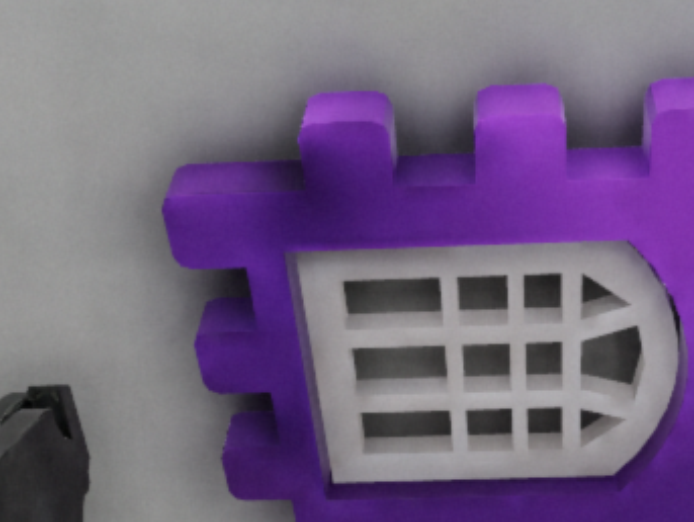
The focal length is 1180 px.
Along the viewing direction, how far away is point <179, 77>? -> The scene depth at point <179, 77> is 3.7 inches.
point <270, 302> further than 8.6 inches from cam
Reply YES or NO. -> NO
Is point <474, 175> nearer to the point the photo was taken from than point <140, 502>? Reply YES or NO. -> YES
